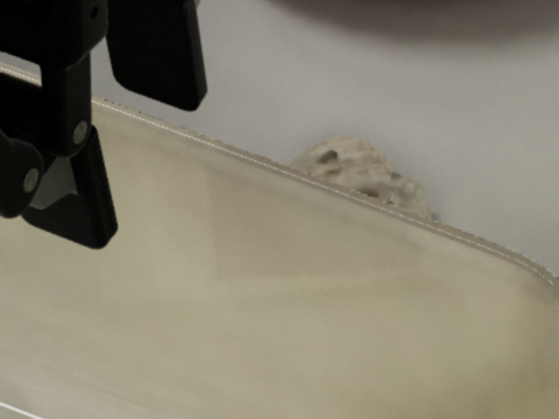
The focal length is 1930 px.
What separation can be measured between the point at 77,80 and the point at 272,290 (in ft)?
0.327

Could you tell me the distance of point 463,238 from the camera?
405mm

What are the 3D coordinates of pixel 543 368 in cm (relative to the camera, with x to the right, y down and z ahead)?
(5.8, 3.5, 41.9)

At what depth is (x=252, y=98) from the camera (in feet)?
1.957

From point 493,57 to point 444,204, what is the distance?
5.7 centimetres

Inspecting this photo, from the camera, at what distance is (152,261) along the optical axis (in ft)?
1.553

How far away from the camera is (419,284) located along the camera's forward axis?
0.424m

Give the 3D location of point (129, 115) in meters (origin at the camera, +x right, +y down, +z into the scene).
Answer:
(-0.033, -0.021, 0.430)

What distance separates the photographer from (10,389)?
54.0cm

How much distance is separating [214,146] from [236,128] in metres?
0.168

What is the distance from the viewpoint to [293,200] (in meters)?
0.423

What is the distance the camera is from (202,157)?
427mm

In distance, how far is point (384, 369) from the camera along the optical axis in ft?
1.512

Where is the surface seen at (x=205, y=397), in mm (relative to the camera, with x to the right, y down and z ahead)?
(-20, 50, 516)

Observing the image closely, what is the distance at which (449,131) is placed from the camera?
22.97 inches
